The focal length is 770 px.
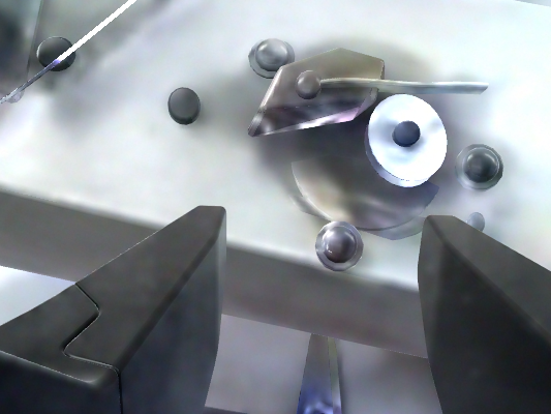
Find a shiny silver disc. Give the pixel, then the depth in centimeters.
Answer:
(388, 157), 17.5 centimeters

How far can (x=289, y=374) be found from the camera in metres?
0.396

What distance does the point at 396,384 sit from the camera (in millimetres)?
396

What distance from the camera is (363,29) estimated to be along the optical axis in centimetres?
19.5

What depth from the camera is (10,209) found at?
19.9 centimetres

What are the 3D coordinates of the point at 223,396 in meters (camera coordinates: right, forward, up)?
(-0.026, 0.393, -0.097)

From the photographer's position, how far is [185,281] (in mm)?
81

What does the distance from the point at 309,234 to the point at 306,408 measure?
0.222 m

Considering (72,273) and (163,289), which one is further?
(72,273)

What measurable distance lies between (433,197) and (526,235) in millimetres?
25

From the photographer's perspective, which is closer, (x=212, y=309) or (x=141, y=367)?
(x=141, y=367)

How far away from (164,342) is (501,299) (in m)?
0.035

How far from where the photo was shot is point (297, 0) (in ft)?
0.651

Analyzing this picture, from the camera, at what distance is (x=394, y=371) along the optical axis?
397 millimetres

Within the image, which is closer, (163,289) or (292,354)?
(163,289)

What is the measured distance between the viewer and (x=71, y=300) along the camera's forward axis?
73mm

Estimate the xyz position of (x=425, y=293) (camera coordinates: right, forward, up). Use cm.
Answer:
(2.1, 10.7, -1.2)

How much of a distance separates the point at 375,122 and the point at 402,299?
0.150 feet
